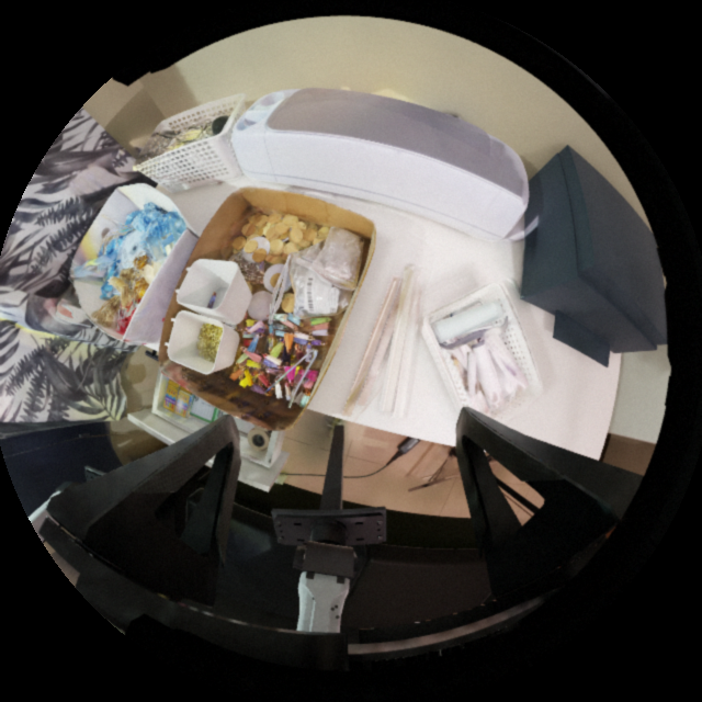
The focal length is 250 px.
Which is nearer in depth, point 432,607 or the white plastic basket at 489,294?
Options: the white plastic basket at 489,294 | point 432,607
the white plastic basket at 489,294

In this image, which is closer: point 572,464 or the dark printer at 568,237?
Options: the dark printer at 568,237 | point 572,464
point 572,464

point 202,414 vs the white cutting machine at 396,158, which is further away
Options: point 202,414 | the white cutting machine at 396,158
point 202,414

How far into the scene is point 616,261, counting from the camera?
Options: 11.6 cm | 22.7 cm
22.7 cm

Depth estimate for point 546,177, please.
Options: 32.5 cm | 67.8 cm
32.5 cm

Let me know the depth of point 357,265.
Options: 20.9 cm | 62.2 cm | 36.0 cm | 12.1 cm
36.0 cm

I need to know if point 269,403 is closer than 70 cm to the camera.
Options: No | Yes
Yes

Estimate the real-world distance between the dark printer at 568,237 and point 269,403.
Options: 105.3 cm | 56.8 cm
56.8 cm

